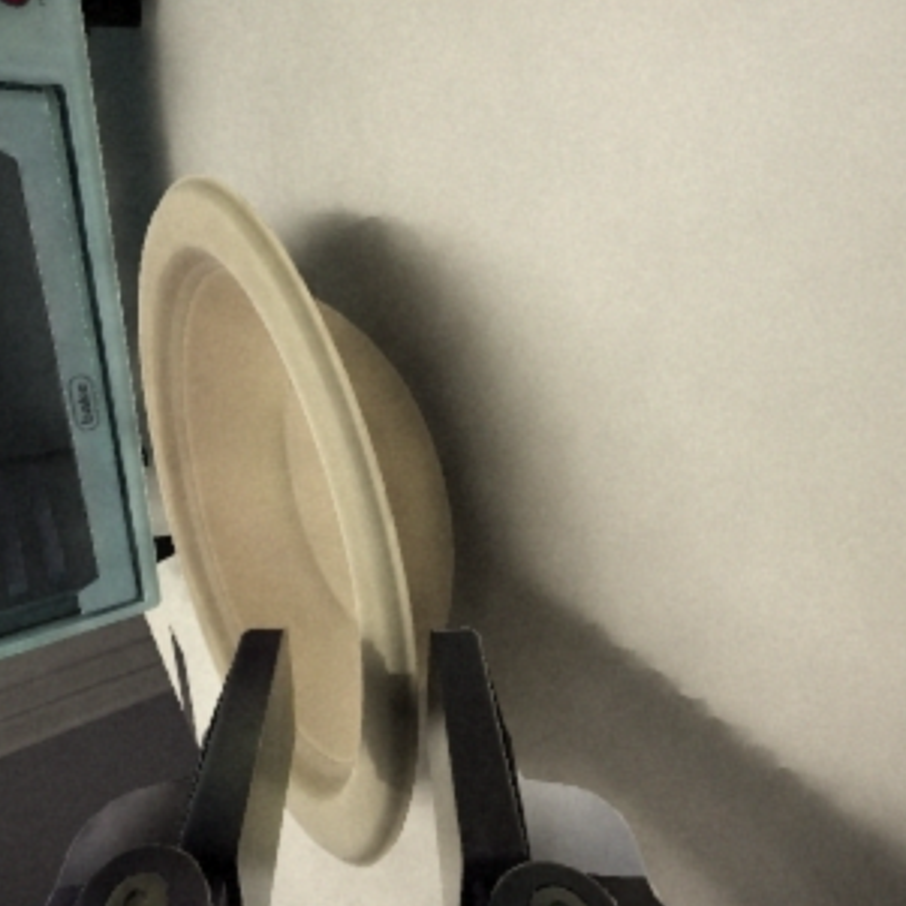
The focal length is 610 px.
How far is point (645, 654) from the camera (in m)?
0.094
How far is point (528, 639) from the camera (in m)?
0.118
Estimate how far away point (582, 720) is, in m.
0.110
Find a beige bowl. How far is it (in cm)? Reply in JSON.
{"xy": [245, 407], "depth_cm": 20.1}
